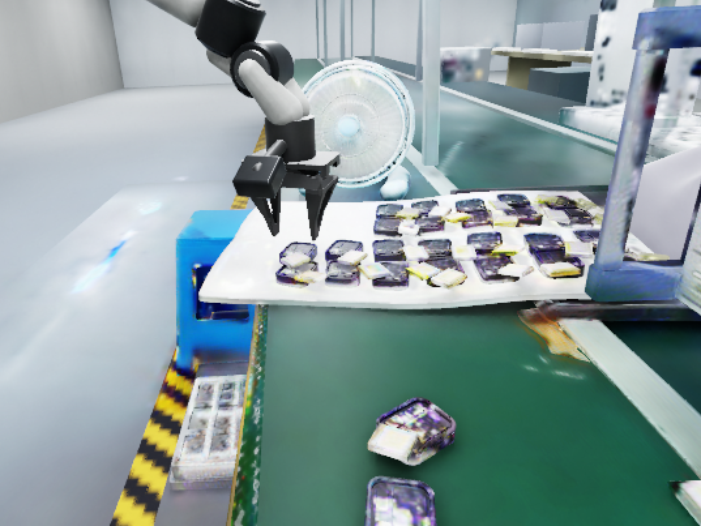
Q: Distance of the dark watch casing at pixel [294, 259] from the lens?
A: 57 centimeters.
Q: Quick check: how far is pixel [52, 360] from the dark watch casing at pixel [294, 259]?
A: 147 centimeters.
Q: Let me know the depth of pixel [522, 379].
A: 42 centimeters.
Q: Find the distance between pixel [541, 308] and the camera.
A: 51 centimeters.
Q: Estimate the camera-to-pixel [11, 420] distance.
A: 136 centimeters.
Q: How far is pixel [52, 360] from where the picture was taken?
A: 161 centimeters.
